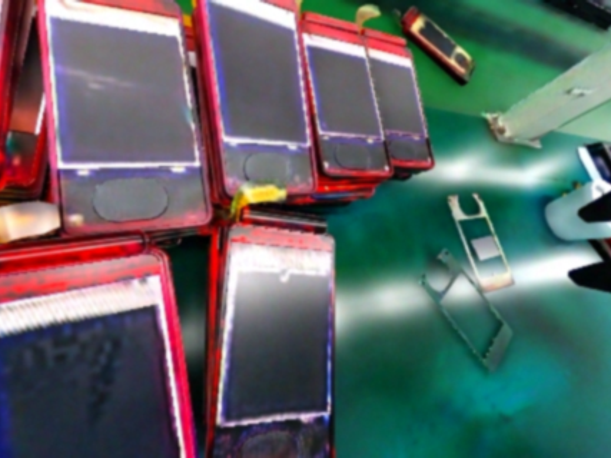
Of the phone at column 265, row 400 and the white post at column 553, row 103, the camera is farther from the white post.
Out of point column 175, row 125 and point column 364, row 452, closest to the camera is point column 175, row 125.
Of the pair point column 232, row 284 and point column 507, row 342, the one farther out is point column 507, row 342.
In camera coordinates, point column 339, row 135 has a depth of 17 cm.
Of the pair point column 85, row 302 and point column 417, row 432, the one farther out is point column 417, row 432.
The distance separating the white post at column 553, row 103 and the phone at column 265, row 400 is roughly 41 cm.
